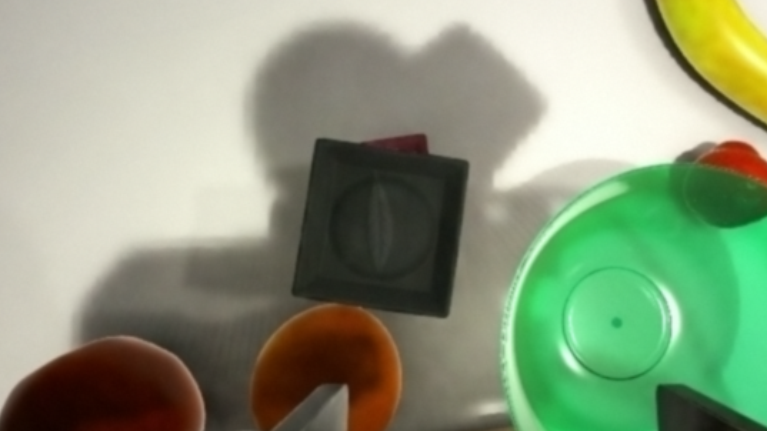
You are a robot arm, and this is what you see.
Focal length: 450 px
Edge to edge, the grey block spans 5 cm.
For the yellow banana versus the grey block, closer to the camera is the grey block.
